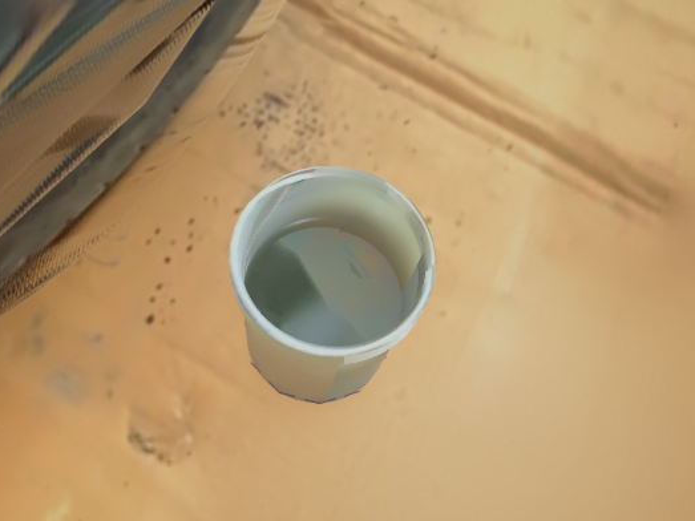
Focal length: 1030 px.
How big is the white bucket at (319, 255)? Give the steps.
Physical size ≈ 12.0 cm
Opposite edges: (242, 213), (399, 341)
Size in the image = √((399 - 242)² + (341 - 213)²) = 203 px
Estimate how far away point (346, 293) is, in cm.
66.8
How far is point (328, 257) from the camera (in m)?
0.678
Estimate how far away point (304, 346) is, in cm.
57.9
